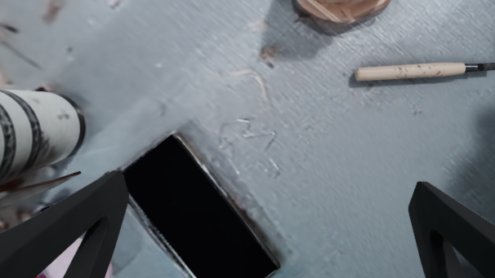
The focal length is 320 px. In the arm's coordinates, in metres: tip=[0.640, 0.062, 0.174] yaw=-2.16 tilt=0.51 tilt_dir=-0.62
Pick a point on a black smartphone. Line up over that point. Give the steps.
Black smartphone: at (192, 222)
Going straight down, the gripper lands at: (264, 126)
Gap right in the image ≈ -0.066 m
Gap up in the image ≈ -0.091 m
Image right, in the arm's axes = (cos(yaw), sin(yaw)) = (cos(-2.16), sin(-2.16)) = (-0.556, -0.831)
Image up, in the arm's axes = (-sin(yaw), cos(yaw)) = (0.831, -0.556)
Move = gap right × image right + gap up × image up = -0.066 × (-0.556, -0.831) + (-0.091) × (0.831, -0.556) = (-0.039, 0.105) m
Goal = tip + move = (0.640, 0.062) + (-0.039, 0.105) = (0.601, 0.167) m
Length of the move = √((-0.039)² + 0.105²) = 0.112 m
Lined up to begin with (within 0.02 m)? 0.112 ≥ 0.02, so no
